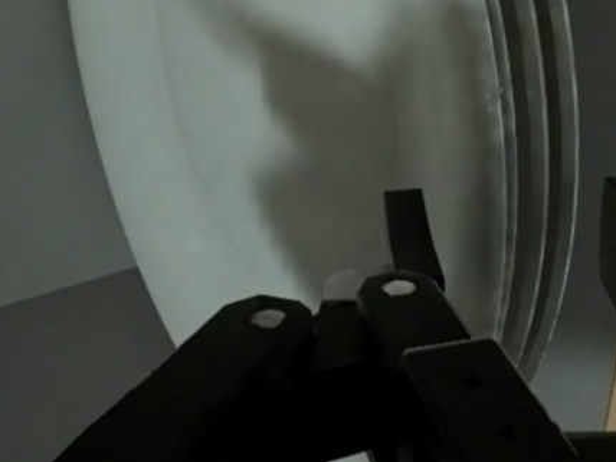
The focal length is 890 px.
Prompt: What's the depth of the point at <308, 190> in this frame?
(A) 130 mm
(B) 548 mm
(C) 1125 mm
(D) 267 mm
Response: D

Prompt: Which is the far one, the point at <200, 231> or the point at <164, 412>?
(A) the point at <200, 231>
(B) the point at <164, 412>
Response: A

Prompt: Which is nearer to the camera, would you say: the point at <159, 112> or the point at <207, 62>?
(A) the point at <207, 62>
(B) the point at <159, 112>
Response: A

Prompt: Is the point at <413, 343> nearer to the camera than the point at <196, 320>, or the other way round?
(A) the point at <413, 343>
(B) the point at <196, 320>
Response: A

